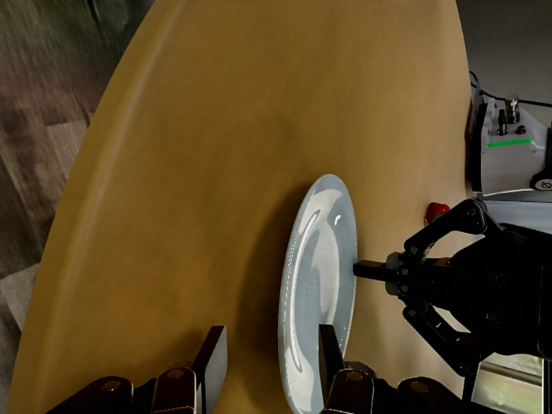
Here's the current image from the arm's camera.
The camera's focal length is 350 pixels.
| the spot at (410, 310) range from camera | 26.1 centimetres |
| distance the spot at (208, 80) to the spot at (321, 206) | 10.3 centimetres |
| foreground pick, the spot at (347, 206) vs the spot at (283, 44) | the spot at (283, 44) |
| closer to viewer the spot at (253, 236) vs the spot at (208, 80) | the spot at (208, 80) |
